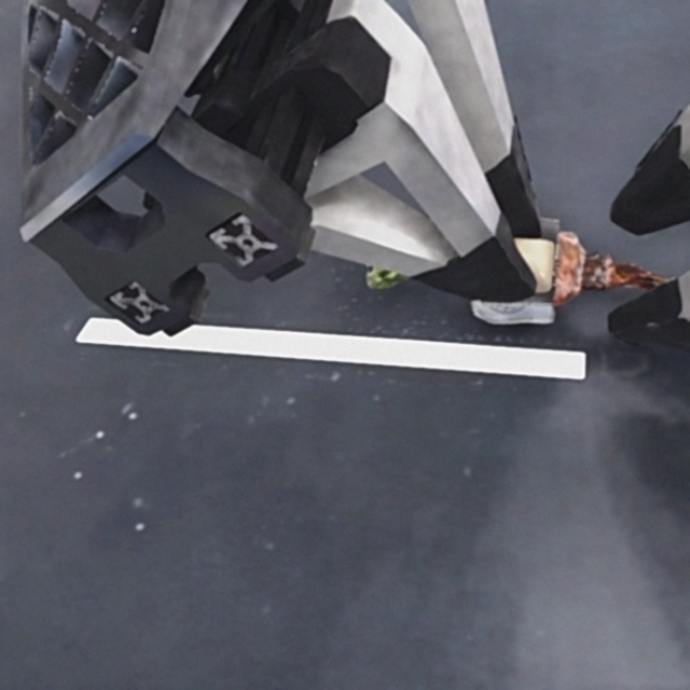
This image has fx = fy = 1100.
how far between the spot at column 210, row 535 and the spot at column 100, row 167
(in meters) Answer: Around 0.121 m
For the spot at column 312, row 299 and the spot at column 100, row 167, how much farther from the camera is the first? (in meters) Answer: Around 0.142 m
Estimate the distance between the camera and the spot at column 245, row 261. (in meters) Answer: Around 0.189 m
